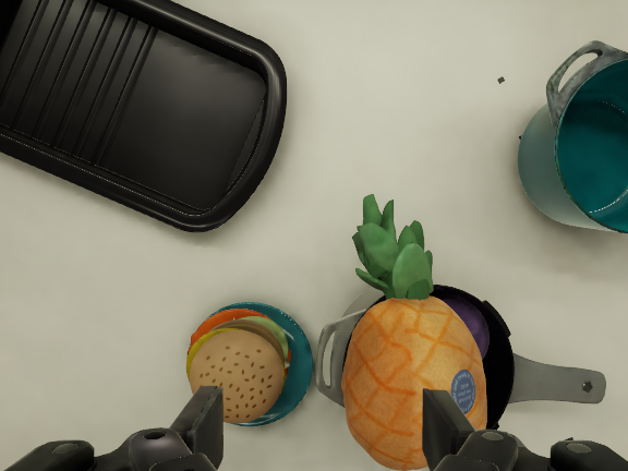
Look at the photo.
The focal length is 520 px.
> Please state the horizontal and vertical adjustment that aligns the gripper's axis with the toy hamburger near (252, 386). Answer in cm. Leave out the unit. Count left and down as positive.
[+4.9, +4.7]
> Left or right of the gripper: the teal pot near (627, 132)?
right
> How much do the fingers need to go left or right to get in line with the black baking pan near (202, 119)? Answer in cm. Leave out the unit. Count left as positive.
+9.7
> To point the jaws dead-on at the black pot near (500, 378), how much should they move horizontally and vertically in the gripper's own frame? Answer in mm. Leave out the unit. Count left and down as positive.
[-120, +41]
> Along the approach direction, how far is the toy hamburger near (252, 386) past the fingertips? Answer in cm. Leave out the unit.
17.5
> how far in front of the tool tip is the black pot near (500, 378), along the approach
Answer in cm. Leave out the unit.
17.5
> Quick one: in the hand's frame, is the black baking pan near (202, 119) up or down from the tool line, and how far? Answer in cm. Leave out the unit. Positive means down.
-14.7
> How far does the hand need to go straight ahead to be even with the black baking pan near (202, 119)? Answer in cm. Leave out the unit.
23.7
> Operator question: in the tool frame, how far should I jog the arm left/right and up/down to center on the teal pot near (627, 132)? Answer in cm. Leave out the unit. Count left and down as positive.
[-24.0, -13.6]
